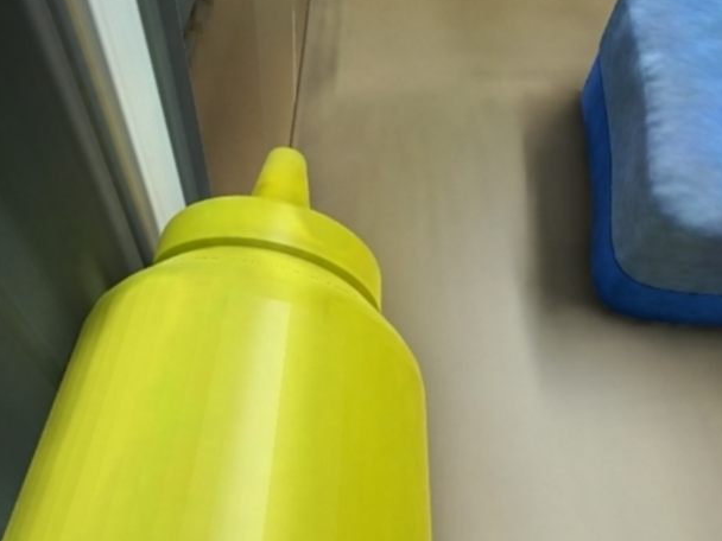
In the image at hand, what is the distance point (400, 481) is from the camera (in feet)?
0.164

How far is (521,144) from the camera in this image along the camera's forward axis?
12.3 centimetres

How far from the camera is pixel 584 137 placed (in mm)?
126

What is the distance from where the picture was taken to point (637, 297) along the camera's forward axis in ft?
0.300

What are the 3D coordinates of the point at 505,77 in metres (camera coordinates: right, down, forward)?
(0.030, -0.045, 0.138)

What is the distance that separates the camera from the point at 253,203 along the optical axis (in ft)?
0.205

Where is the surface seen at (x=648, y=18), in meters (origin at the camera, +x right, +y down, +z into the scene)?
(0.045, -0.042, 0.104)

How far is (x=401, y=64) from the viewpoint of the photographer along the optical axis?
140 mm

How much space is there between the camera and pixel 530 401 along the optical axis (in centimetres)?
8.6

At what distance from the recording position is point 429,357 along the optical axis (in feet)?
0.291

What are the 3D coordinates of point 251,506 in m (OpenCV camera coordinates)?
(-0.009, 0.018, 0.040)

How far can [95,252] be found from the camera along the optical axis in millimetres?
60
